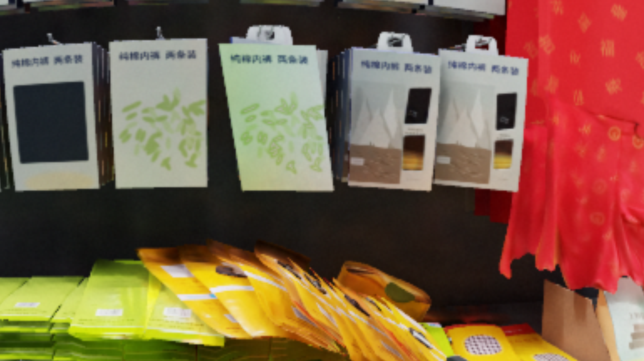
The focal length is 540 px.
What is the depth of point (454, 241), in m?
1.07
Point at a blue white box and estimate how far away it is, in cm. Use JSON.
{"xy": [467, 141], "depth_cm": 74.0}
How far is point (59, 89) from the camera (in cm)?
66.5
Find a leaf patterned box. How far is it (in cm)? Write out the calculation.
Location: (285, 112)
Edge pixels: (266, 40), (287, 190)
Size in pixels = √((287 - 266)² + (190 - 40)²) = 151 px
True size ≈ 20.4 cm
Depth = focal length × true size / size in pixels = 540 × 20.4 / 151 = 73.0 cm
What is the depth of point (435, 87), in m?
0.71
